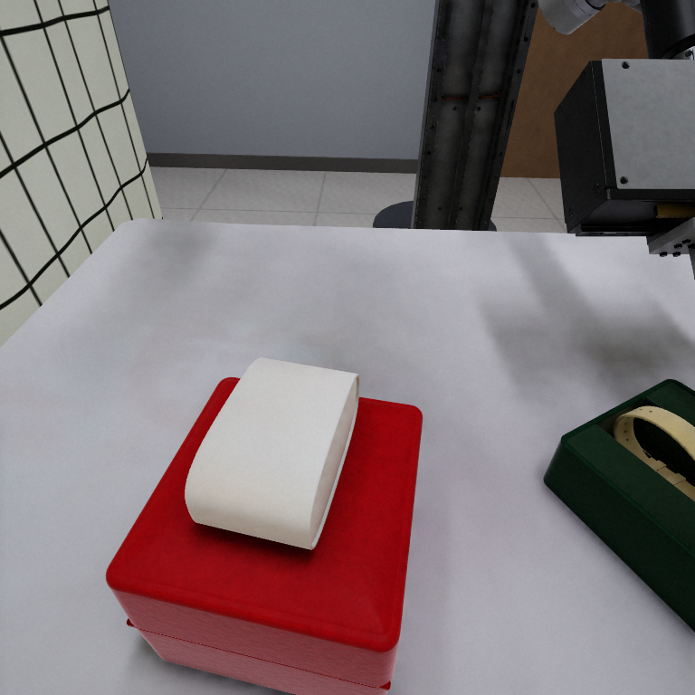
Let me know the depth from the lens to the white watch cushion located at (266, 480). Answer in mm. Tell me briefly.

About 147 millimeters.

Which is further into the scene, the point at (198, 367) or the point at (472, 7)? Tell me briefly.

I'd go with the point at (472, 7).

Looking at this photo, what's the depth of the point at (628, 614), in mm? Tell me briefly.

It's 223 millimeters away.

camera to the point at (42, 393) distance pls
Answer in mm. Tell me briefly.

Estimated at 324 millimeters.

